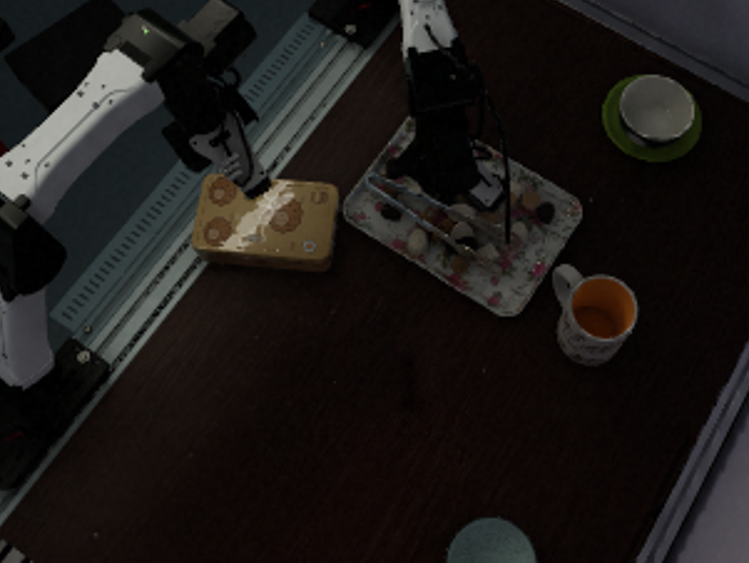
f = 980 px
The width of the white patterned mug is 10 cm.
